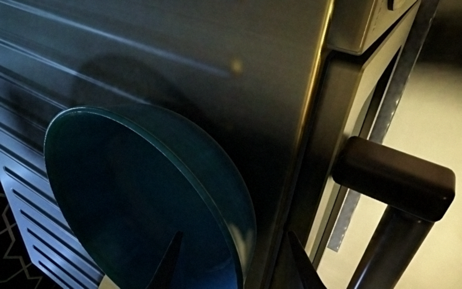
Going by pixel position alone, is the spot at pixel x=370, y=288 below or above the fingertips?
below
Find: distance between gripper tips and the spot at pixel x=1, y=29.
199 mm
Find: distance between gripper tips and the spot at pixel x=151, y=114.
61 mm
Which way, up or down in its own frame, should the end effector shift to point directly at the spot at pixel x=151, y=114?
up
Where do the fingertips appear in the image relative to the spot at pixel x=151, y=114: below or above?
below
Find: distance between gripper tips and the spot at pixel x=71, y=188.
99 mm
